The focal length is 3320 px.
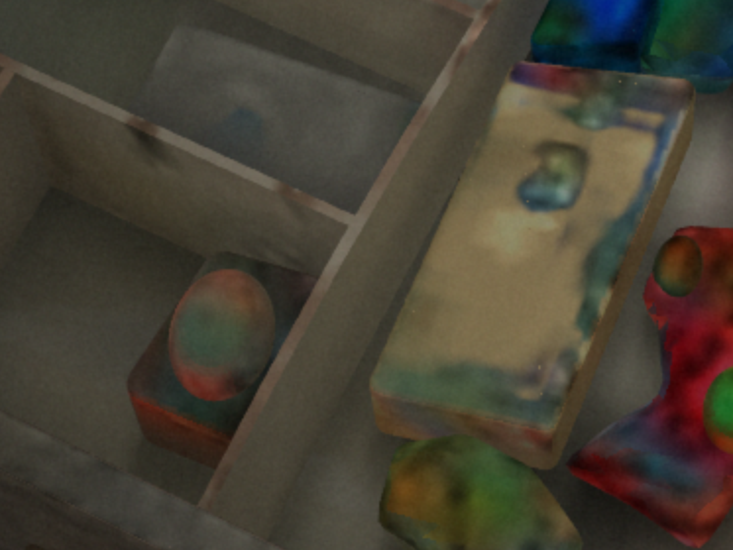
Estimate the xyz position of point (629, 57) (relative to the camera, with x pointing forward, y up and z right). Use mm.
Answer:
(487, 32, 39)

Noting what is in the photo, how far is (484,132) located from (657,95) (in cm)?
2.6

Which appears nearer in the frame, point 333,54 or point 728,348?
point 728,348

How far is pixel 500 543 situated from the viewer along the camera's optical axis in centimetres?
45.0

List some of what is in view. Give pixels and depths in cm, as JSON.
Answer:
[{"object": "small red three-armed toy", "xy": [712, 299], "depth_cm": 47.3}, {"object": "small box", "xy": [592, 140], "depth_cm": 47.9}]

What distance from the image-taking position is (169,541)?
43.2cm

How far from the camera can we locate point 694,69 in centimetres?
48.5

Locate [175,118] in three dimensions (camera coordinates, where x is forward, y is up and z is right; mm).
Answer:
(491, 23, -28)

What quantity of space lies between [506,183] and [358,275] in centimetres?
2.8

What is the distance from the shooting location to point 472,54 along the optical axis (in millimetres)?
472

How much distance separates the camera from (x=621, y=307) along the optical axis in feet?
1.594

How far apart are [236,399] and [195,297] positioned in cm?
1.7

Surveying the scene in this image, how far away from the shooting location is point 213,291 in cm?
45.7

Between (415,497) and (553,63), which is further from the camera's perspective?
(553,63)

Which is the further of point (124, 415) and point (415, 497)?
point (124, 415)

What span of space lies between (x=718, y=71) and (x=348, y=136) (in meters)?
0.055

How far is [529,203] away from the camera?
47.6 cm

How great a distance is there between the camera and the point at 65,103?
468 mm
